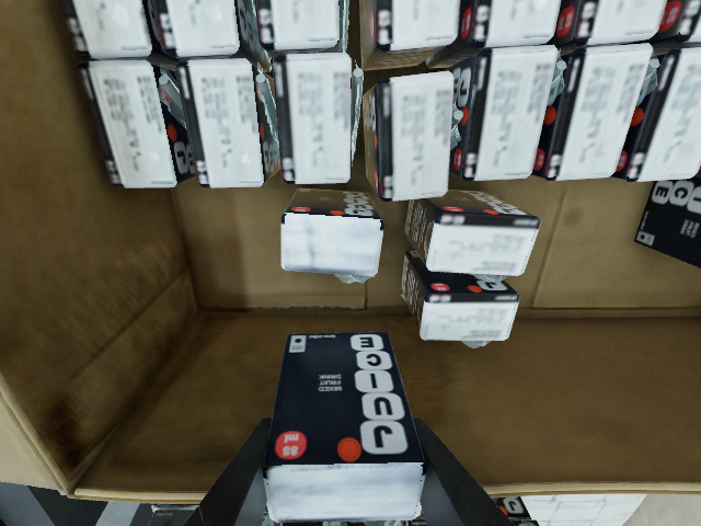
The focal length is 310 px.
Looking through the camera, the point at (410, 490) is about 9.6 cm away.
From where the picture was taken, the juice carton seen at (347, 403) is about 10.7 cm away.
Between the juice carton seen at (347, 403) and the point at (609, 153), the distance is 15.1 cm.
The depth of the point at (467, 318) is 17.3 cm.
From the viewpoint of this photo, the point at (33, 31) is 9.9 cm away.
Of the point at (609, 153) and the point at (70, 271), the one sitting further away is the point at (609, 153).
Depth-wise, of the point at (382, 456) and the point at (537, 91), the nearer is the point at (382, 456).
The vector from the point at (382, 456) to the point at (537, 91) has a length of 14.6 cm.
